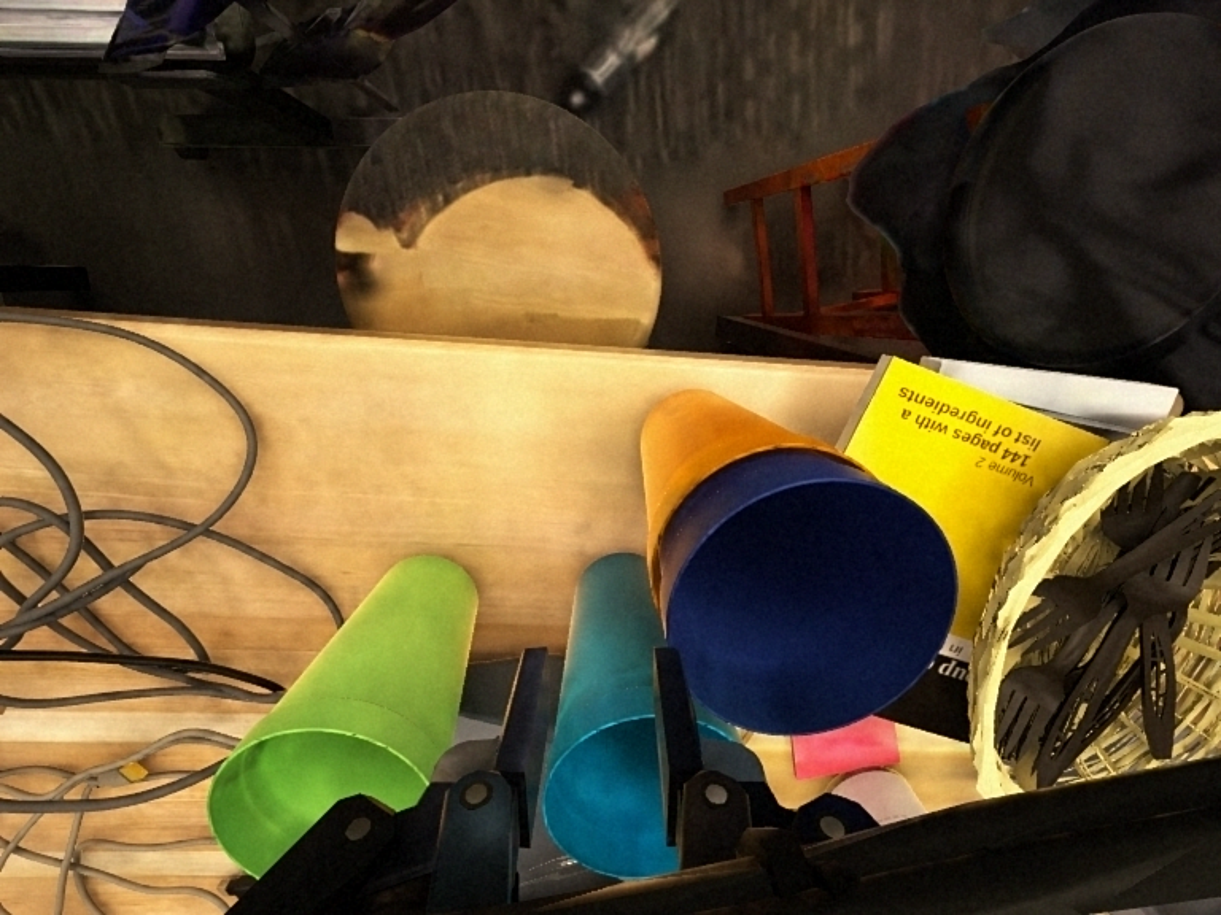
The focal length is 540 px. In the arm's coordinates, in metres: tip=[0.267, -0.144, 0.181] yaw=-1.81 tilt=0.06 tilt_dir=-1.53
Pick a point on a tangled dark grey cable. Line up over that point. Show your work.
Tangled dark grey cable: pixel (72, 601)
Where the gripper would land: (589, 452)
Gap right in the image ≈ -0.253 m
Gap up in the image ≈ -0.050 m
Image right, in the arm's axes = (cos(yaw), sin(yaw)) = (cos(-1.81), sin(-1.81)) = (-0.237, -0.972)
Image up, in the arm's axes = (-sin(yaw), cos(yaw)) = (0.972, -0.237)
Move = gap right · image right + gap up · image up = -0.253 · (-0.237, -0.972) + (-0.050) · (0.972, -0.237) = (0.011, 0.258) m
New position = tip + move = (0.267, -0.144) + (0.011, 0.258) = (0.278, 0.114) m
Length of the move = √(0.011² + 0.258²) = 0.258 m
Lined up already (within 0.02 m)? 0.258 ≥ 0.02, so no
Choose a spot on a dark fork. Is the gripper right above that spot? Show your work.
Dark fork: pixel (1067, 596)
Where the gripper would land: (589, 452)
Gap right in the image ≈ 0.237 m
Gap up in the image ≈ -0.050 m
Image right, in the arm's axes = (cos(yaw), sin(yaw)) = (cos(-1.81), sin(-1.81)) = (-0.237, -0.972)
Image up, in the arm's axes = (-sin(yaw), cos(yaw)) = (0.972, -0.237)
Move = gap right · image right + gap up · image up = 0.237 · (-0.237, -0.972) + (-0.050) · (0.972, -0.237) = (-0.105, -0.219) m
New position = tip + move = (0.267, -0.144) + (-0.105, -0.219) = (0.162, -0.363) m
Length of the move = √((-0.105)² + (-0.219)²) = 0.243 m
Lined up (within 0.02 m)? 0.243 ≥ 0.02, so no
